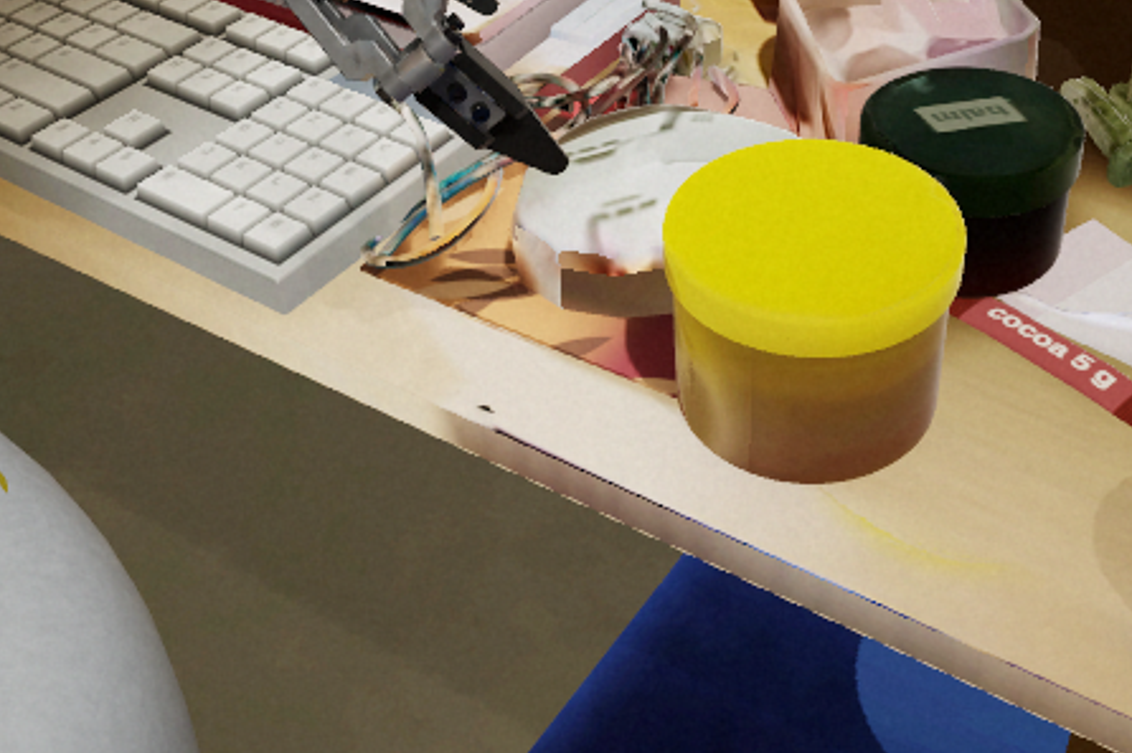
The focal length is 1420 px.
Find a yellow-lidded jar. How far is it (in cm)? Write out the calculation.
Location: (859, 404)
Endpoints: (675, 386), (936, 398)
Apparent size = sqrt((936 - 675)**2 + (398 - 386)**2) = 261 px
True size ~ 8.4 cm
Depth = focal length * true size / apparent size = 1420 * 8.4 / 261 = 45.7 cm
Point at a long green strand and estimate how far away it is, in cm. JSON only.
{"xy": [1123, 130], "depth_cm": 59.4}
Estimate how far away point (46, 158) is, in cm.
56.6
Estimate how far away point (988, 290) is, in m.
0.513
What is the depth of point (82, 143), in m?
0.564
